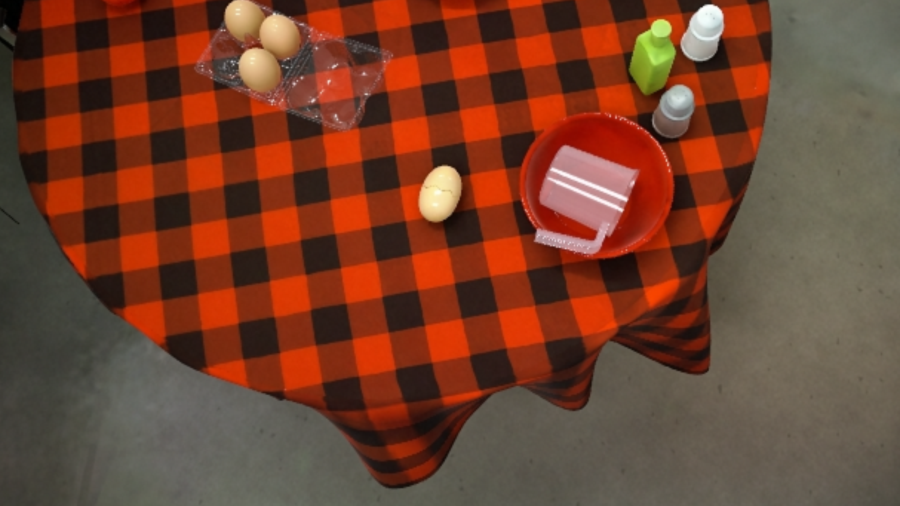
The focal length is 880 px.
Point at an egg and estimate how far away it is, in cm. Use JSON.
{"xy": [257, 63], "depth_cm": 98.1}
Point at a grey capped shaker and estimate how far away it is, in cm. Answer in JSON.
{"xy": [672, 112], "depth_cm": 95.9}
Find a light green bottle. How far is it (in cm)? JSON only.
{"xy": [656, 70], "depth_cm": 96.5}
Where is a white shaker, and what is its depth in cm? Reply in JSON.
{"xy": [700, 43], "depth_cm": 100.4}
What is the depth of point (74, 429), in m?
1.676
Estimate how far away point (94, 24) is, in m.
1.074
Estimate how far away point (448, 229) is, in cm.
98.9
